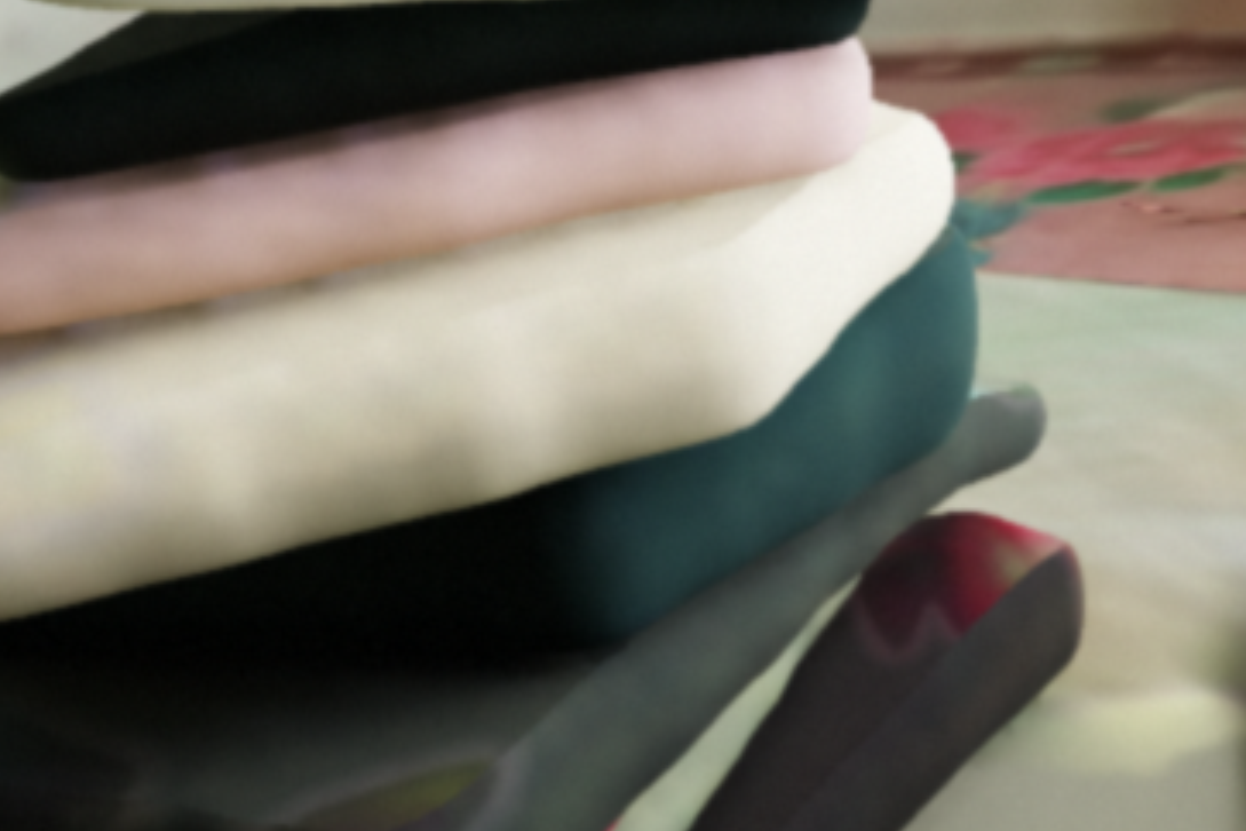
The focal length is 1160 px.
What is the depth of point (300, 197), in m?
0.225
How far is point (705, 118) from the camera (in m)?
0.241
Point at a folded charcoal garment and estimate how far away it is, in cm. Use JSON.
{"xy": [269, 818], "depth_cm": 21.8}
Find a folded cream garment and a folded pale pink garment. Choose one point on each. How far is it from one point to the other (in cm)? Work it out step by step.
Folded cream garment: pixel (437, 348), depth ≈ 20.1 cm
Folded pale pink garment: pixel (66, 245), depth ≈ 21.5 cm
Offset across the image ≈ 7.5 cm
Depth offset = 21.5 − 20.1 = 1.4 cm
Straight-line distance = √(offset across the image² + depth offset²) = √(7.5² + 1.4²) = 7.6 cm
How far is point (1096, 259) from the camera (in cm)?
119.6
